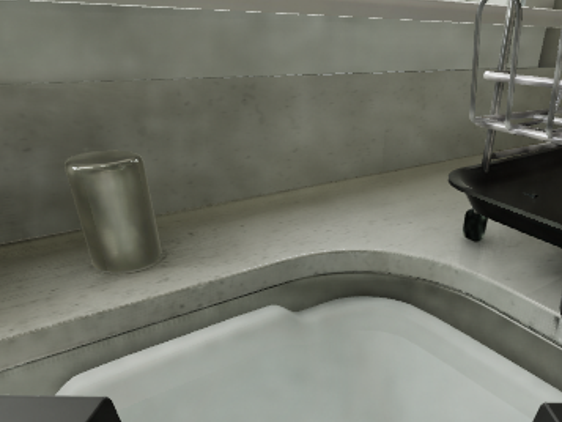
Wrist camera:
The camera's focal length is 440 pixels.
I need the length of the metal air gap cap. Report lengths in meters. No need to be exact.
0.07 m
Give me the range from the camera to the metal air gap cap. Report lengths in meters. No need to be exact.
0.26 m
